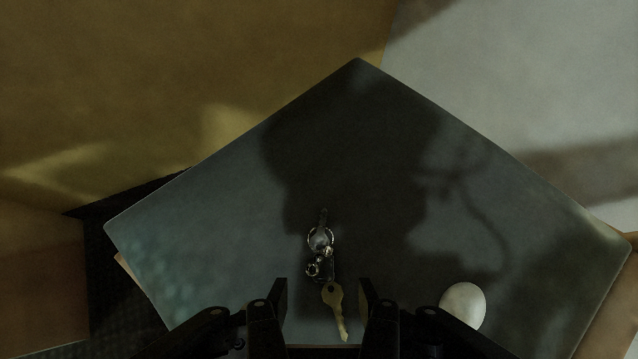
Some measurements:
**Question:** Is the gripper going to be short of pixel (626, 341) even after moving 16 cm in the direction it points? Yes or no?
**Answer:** No.

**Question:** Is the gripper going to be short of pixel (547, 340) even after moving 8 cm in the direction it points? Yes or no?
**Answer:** No.

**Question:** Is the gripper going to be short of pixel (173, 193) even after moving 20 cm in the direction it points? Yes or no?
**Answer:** No.

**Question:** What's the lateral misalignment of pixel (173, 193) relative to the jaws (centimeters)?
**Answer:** For pixel (173, 193): 17.8 cm left.

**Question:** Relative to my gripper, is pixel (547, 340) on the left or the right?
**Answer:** For pixel (547, 340), it's right.

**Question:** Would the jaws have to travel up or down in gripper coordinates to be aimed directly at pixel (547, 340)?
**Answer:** Shift down.

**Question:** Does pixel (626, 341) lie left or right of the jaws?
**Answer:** Looks like right.

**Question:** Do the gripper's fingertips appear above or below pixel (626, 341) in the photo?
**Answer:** In the photo, the gripper's fingertips are above pixel (626, 341).

